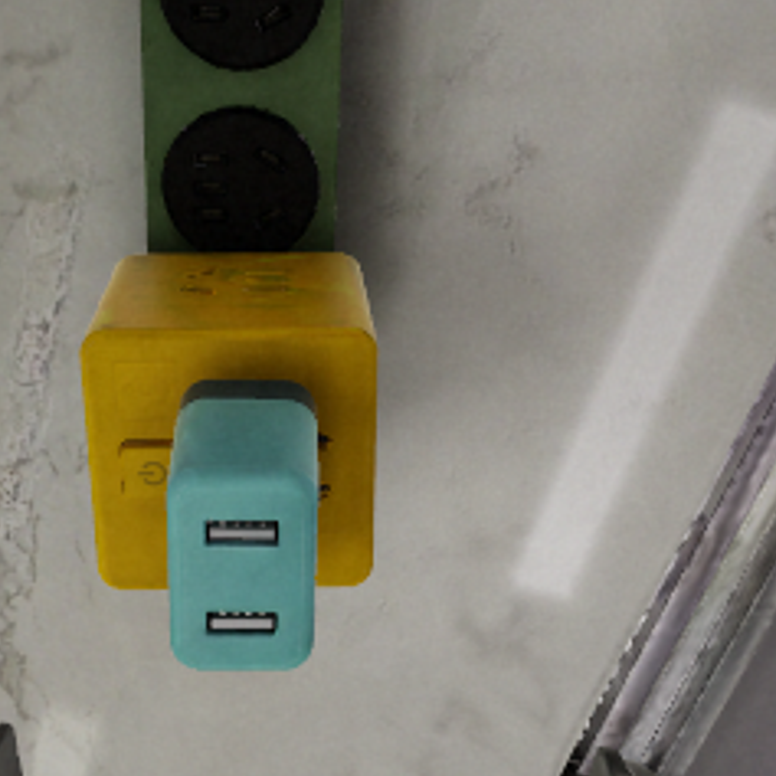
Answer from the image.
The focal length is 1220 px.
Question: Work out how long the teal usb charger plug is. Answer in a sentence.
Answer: The overall length of the teal usb charger plug works out to 5.6 cm.

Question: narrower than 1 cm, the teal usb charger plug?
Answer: no

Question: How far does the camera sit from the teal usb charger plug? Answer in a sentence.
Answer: From where the picture was taken, the teal usb charger plug is about 20.4 cm away.

